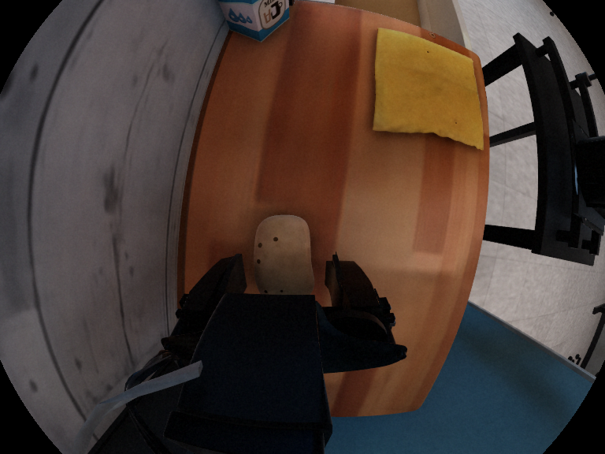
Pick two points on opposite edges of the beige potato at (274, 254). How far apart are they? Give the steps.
True size ≈ 3.4 cm
Opposite edges: (253, 254), (311, 254)
Apparent size = 311 - 253 = 58 px
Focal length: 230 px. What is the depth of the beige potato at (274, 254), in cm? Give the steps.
Depth = focal length · true size / apparent size = 230 · 3.4 / 58 = 13.5 cm
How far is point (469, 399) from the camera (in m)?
0.177
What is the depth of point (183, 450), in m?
0.068
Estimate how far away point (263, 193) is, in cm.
15.6
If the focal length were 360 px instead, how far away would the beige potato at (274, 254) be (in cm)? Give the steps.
Depth = focal length · true size / apparent size = 360 · 3.4 / 58 = 21.1 cm
